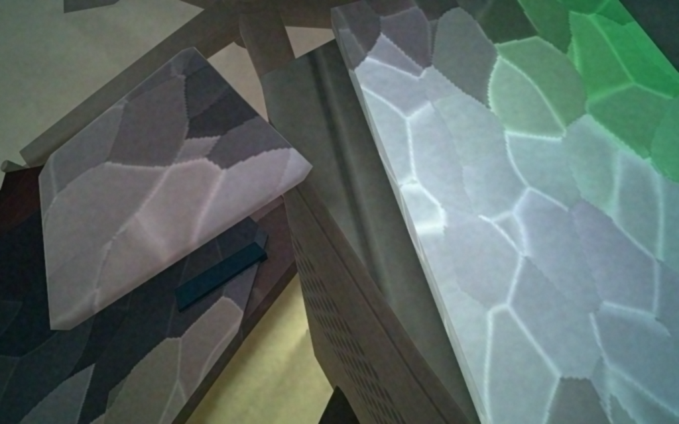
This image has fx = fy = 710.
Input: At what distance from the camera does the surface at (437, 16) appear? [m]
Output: About 0.197 m
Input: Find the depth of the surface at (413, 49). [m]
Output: About 0.190 m
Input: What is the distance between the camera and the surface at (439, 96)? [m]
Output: About 0.180 m
